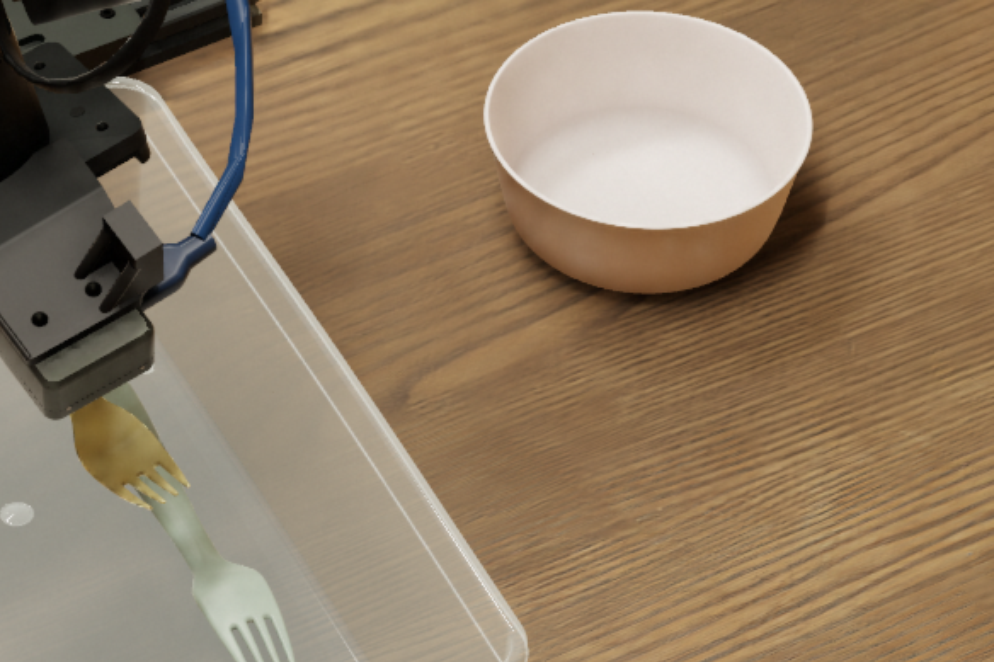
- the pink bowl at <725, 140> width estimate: 0.11 m
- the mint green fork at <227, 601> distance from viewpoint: 1.68 m
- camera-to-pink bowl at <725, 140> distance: 1.85 m
